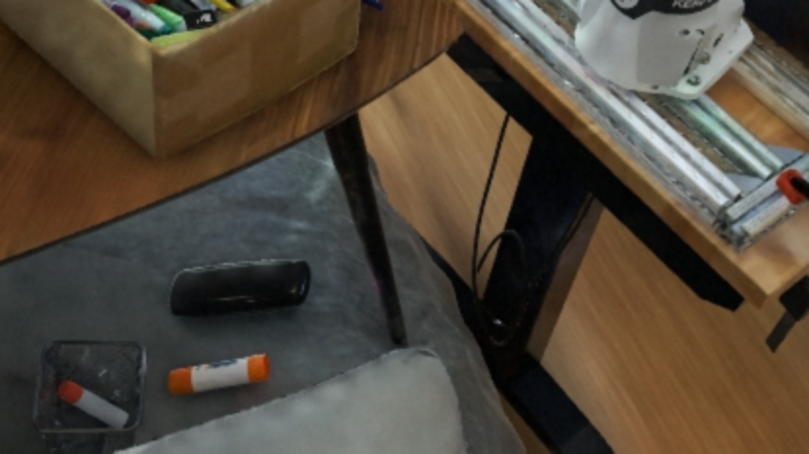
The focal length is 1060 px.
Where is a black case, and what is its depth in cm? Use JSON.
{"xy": [201, 285], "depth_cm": 120.5}
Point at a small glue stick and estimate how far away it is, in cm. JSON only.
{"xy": [100, 412], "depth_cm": 106.7}
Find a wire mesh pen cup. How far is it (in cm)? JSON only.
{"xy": [78, 423], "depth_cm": 108.6}
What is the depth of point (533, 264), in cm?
141.3
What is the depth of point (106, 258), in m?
1.238
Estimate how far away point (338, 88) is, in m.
0.850
